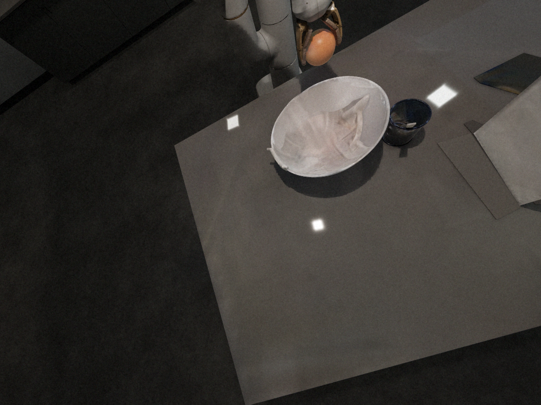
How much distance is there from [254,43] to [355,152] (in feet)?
2.347

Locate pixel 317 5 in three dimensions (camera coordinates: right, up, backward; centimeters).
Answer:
(10.7, 47.0, -49.9)

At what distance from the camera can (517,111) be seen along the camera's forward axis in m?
0.515

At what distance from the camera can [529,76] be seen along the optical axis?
25.62 inches

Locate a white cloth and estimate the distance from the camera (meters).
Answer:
[317,138], 0.705 meters

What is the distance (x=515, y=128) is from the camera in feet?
1.737

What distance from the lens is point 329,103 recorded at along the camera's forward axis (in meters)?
0.682

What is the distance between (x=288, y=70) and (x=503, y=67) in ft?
2.581

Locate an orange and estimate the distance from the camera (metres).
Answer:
(321,39), 0.567 metres

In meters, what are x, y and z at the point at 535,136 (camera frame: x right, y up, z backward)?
(0.547, 0.144, -0.497)

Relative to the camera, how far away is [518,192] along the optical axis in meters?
0.566

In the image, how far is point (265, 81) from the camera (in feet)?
5.184

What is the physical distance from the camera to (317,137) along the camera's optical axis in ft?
2.313

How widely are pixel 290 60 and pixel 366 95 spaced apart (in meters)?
0.659

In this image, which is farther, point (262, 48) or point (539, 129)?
point (262, 48)

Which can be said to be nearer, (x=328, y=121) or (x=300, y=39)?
(x=300, y=39)

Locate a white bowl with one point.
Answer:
(334, 99)

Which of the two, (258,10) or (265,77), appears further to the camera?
(265,77)

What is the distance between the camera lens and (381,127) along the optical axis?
0.543 m

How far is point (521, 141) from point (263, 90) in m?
1.398
